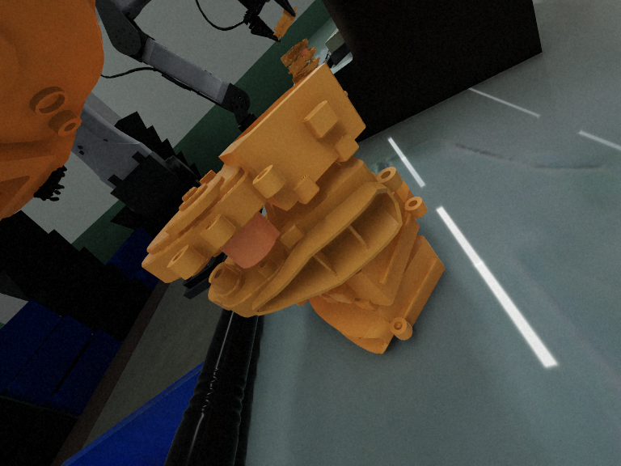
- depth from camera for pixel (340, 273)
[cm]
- 10.3 centimeters
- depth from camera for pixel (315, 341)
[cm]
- 17.3 centimeters
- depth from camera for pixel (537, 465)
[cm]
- 8.4 centimeters
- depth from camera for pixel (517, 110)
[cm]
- 19.0 centimeters
